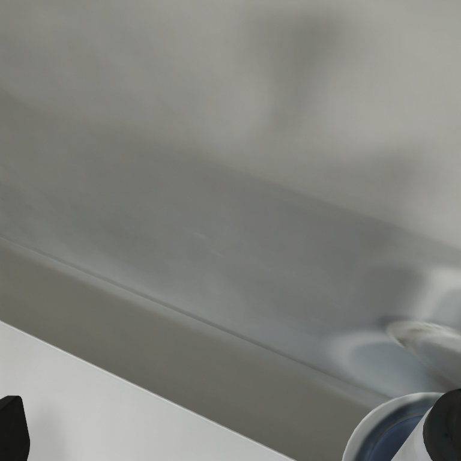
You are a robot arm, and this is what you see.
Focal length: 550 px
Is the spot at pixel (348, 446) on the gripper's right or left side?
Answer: right
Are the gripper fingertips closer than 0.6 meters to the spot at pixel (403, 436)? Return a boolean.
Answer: true
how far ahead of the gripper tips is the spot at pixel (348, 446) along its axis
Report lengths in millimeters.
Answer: 168 millimeters
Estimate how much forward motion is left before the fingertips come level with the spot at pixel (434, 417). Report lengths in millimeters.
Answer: 84 millimeters
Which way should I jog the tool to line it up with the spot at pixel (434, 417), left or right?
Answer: right
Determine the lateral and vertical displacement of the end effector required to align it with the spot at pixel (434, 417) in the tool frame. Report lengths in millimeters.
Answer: right: 79 millimeters, then down: 75 millimeters
